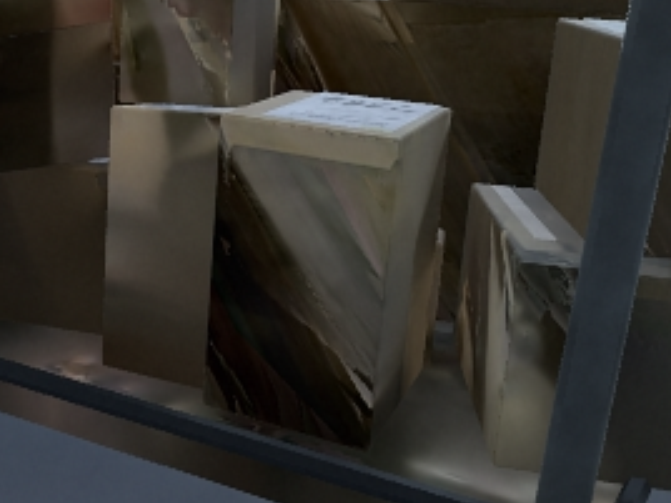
Q1. How far off is the spot at (607, 51) from whoever took this picture? [meters] Answer in a sentence.
A1. The depth is 0.619 m.

Q2. Tell me the distance from the camera to the parcel at (311, 261). [meters] Answer in a sentence.
A2. Its depth is about 0.600 m.

Q3. Checking: how far is the spot at (339, 8) from my camera right now? [meters] Answer in a sentence.
A3. It's roughly 0.791 m from the lens.

Q4. Along the viewing direction, how far away is the spot at (58, 208)? [meters] Tell me briefly.
A4. Roughly 0.722 m from the viewpoint.

Q5. What is the true 3D distance from the parcel at (311, 261) to the spot at (356, 306)? [meters] Tell me briefly.
A5. About 0.035 m.

